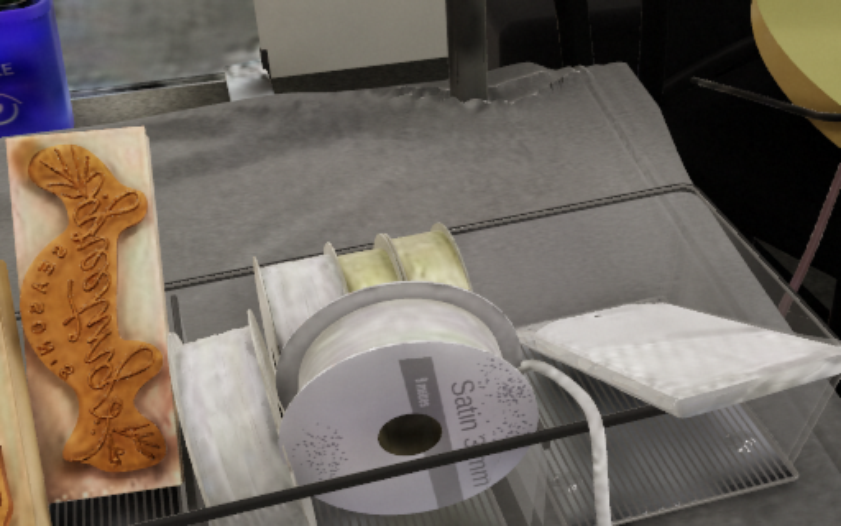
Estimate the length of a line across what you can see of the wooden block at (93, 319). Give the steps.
True size ~ 13.4 cm
Edge pixels: (74, 131), (112, 494)
Size in the image = sqrt((112 - 74)**2 + (494 - 131)**2) = 365 px
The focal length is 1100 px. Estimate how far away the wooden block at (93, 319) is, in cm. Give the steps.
Depth = focal length * true size / size in the image = 1100 * 13.4 / 365 = 40.4 cm
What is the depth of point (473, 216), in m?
0.560
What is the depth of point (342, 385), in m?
0.323
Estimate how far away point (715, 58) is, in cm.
126.8
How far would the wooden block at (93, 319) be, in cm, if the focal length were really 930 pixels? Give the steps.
Depth = focal length * true size / size in the image = 930 * 13.4 / 365 = 34.1 cm
